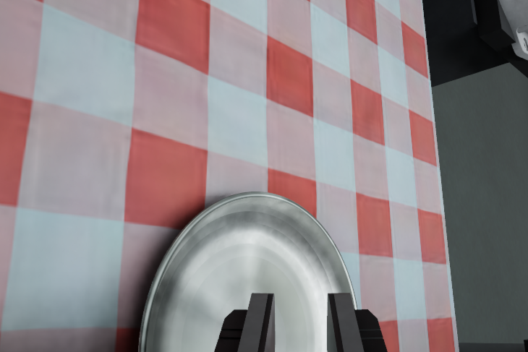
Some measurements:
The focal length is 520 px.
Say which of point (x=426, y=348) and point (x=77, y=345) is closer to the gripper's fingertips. point (x=77, y=345)
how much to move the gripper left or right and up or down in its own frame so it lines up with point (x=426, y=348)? right by 0.088 m, down by 0.130 m
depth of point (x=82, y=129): ~0.204 m
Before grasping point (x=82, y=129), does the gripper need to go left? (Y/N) Y
